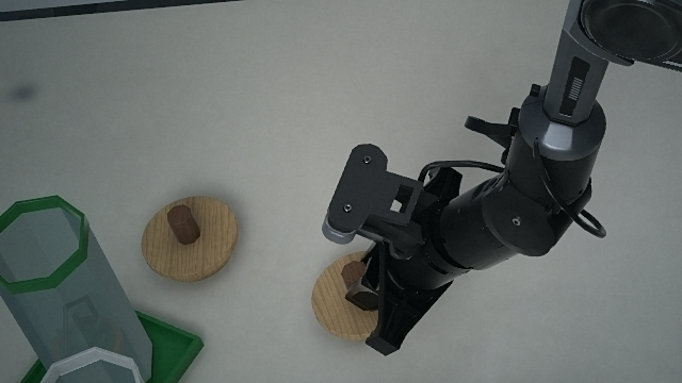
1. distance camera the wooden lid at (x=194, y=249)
about 1.69m
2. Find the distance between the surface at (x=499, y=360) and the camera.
about 1.58m
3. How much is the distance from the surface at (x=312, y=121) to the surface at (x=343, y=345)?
about 0.24m
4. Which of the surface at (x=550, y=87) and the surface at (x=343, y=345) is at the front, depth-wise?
the surface at (x=550, y=87)
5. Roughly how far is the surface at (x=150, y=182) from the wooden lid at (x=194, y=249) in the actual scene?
about 0.11m
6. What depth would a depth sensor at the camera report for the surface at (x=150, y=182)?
about 1.78m
